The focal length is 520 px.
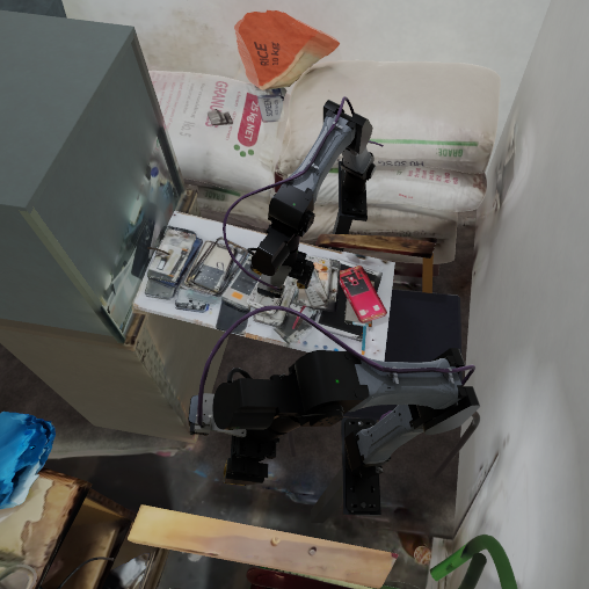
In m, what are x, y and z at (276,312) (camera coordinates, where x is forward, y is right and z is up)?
(1.258, -0.043, -0.044)

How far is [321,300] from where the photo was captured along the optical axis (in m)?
1.262

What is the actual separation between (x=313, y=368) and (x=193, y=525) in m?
0.599

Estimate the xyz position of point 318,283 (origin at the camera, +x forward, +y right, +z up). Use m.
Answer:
(1.287, 0.059, 0.027)

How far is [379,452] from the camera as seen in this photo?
2.998ft

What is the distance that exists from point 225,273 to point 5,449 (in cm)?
59.7

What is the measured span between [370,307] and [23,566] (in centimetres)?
90.1

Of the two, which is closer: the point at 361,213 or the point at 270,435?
the point at 270,435

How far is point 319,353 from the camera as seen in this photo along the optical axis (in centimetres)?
62.4

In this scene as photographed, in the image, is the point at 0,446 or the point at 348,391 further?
the point at 0,446

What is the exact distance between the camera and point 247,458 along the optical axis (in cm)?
71.2

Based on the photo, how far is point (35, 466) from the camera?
104.9 centimetres

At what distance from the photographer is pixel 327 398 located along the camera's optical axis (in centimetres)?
59.4

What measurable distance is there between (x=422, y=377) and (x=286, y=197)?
0.494m

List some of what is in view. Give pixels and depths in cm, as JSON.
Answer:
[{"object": "red phone back cover", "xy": [364, 292], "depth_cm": 132.7}, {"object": "black tablet", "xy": [326, 320], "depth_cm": 127.5}, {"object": "wooden beam", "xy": [244, 551], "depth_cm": 99.2}]

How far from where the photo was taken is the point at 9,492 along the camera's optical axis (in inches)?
39.43

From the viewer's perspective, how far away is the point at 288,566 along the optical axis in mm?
971

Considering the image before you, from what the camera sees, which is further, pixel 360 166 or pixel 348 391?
pixel 360 166
